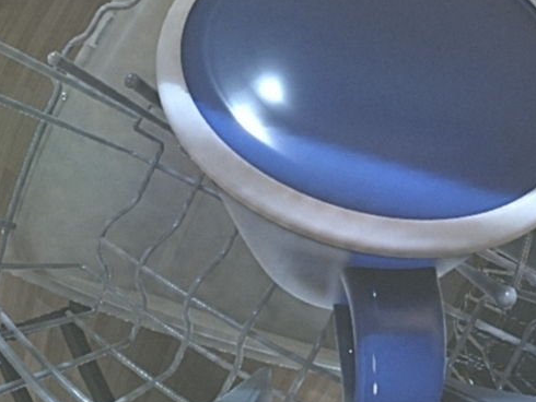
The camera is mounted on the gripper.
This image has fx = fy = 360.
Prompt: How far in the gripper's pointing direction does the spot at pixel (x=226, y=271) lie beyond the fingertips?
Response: around 201 mm

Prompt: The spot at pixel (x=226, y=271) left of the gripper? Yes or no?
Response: yes

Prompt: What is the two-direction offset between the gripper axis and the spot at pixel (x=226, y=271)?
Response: 74 mm to the left, then 114 mm down

